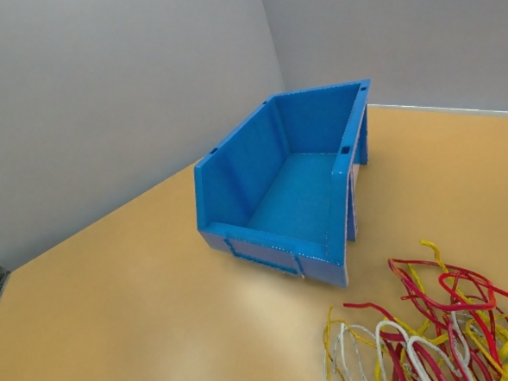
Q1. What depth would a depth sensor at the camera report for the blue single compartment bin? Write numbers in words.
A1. Twenty-eight centimetres.

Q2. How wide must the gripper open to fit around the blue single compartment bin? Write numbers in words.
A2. Fifteen centimetres.

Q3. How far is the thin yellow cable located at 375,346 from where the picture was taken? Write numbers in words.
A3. Twelve centimetres.

